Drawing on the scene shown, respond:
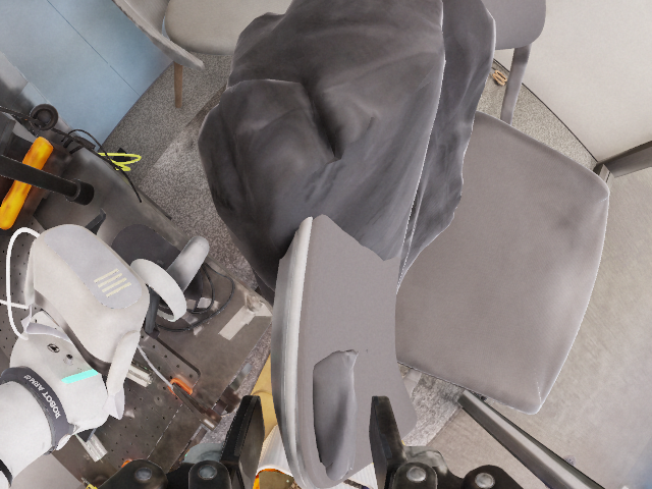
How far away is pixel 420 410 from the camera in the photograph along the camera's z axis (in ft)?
4.04

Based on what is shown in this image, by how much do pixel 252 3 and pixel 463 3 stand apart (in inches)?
38.33

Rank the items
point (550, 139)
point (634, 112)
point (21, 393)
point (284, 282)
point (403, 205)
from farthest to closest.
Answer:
point (550, 139) > point (634, 112) > point (21, 393) > point (403, 205) > point (284, 282)

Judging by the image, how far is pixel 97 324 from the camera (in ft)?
0.90

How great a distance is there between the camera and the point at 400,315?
505mm

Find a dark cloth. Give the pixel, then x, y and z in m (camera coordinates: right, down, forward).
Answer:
(366, 70), at (0.011, -0.049, 0.086)

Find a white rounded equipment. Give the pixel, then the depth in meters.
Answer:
(100, 297), 0.281 meters

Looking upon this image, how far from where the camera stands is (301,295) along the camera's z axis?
9.7 centimetres

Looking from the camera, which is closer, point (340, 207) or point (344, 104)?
point (344, 104)

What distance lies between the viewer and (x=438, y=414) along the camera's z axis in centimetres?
123.3

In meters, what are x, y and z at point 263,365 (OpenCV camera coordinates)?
(-0.239, 0.460, 1.221)

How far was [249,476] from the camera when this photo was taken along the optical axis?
9.1cm

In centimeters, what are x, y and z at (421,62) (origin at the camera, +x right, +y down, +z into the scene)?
(2.8, -5.3, 8.6)

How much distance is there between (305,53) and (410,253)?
0.19 metres

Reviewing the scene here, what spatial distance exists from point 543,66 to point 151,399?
1798 millimetres

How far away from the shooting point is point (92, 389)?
40.3 centimetres

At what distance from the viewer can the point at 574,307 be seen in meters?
0.53

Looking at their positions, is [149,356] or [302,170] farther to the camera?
[149,356]

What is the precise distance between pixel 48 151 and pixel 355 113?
61.7cm
